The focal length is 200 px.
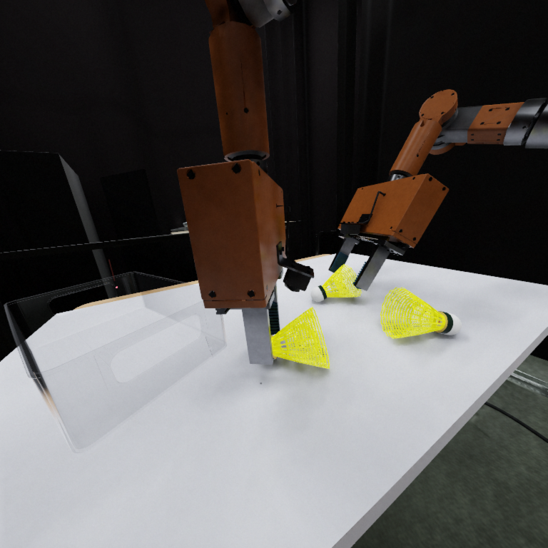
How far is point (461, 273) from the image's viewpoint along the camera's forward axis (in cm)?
44.4

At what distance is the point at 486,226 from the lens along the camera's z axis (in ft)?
3.412

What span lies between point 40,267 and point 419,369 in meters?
1.647

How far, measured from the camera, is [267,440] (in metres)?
0.151

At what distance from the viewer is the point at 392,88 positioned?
4.317 ft

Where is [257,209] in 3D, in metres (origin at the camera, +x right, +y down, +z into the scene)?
(-0.009, -0.038, 0.119)

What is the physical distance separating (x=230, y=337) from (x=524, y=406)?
3.916ft

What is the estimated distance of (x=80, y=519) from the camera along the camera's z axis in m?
0.117

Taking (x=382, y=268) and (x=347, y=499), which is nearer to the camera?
(x=347, y=499)

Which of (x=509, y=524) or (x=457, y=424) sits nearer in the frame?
(x=457, y=424)

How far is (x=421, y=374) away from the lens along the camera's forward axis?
0.647ft

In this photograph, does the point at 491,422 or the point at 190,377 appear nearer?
the point at 190,377

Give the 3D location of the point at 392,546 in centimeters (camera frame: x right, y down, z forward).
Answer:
(27.9, 64.4, 47.9)

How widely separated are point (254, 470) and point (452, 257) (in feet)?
5.038

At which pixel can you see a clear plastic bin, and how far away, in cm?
[86,355], 14.4 cm

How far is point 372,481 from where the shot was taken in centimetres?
12.4

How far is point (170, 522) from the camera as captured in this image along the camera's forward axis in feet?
0.373

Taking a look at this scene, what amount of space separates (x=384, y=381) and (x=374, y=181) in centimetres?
176.0

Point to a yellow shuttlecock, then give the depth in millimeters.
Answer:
(291, 326), 213 millimeters
